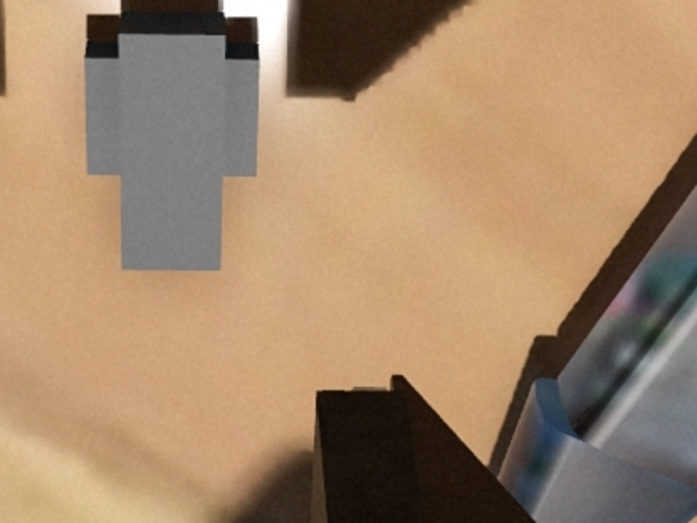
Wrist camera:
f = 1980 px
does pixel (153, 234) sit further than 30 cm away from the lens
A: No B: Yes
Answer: A
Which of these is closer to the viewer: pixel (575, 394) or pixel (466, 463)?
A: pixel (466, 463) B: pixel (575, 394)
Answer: A
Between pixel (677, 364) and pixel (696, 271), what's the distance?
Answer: 0.9 cm.
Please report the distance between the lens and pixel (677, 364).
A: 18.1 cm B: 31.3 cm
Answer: A
